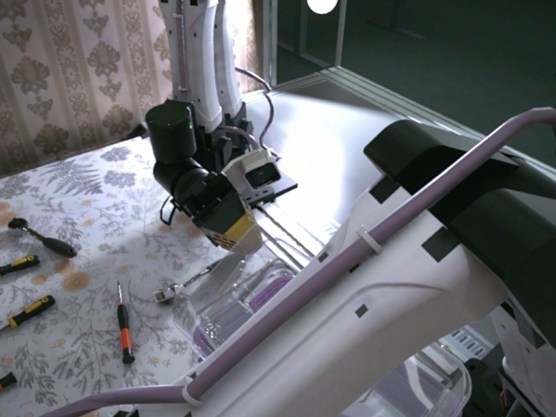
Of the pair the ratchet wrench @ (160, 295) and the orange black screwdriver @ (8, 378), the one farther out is the ratchet wrench.
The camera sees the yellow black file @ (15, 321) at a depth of 62.2 cm.
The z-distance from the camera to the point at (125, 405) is 54.5 cm.
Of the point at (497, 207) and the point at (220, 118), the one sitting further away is the point at (220, 118).
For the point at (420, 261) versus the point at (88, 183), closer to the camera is the point at (420, 261).
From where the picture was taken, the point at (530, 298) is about 17.9 cm away.
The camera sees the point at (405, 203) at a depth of 19.5 cm.
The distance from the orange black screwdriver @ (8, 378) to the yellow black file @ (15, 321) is 9.1 cm.
